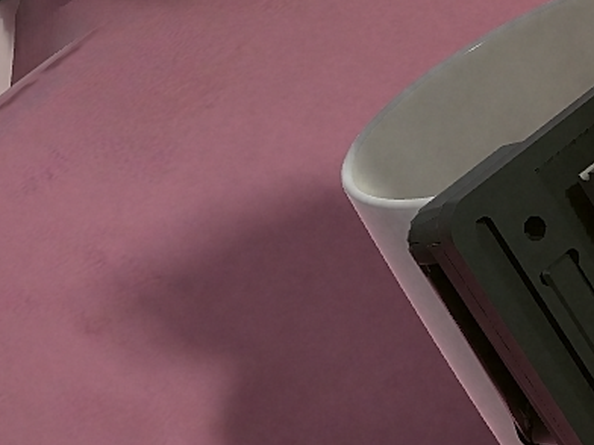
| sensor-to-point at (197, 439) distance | 420 mm. |
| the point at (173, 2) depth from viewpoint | 552 mm. |
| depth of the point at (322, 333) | 437 mm. |
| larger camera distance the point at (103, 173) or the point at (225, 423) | The point at (103, 173). |
